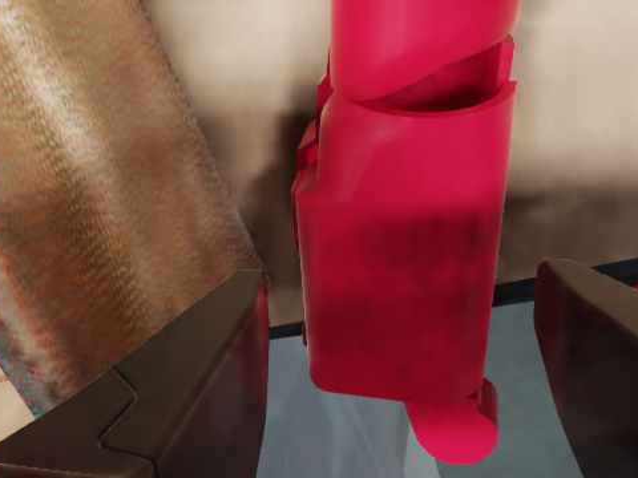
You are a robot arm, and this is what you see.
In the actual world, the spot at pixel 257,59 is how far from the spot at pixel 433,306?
5.2cm

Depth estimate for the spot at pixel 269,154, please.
14.5cm

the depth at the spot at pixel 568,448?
130.5cm

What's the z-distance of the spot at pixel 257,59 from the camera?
13.4cm

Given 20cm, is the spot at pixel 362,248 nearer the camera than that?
yes

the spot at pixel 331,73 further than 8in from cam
no

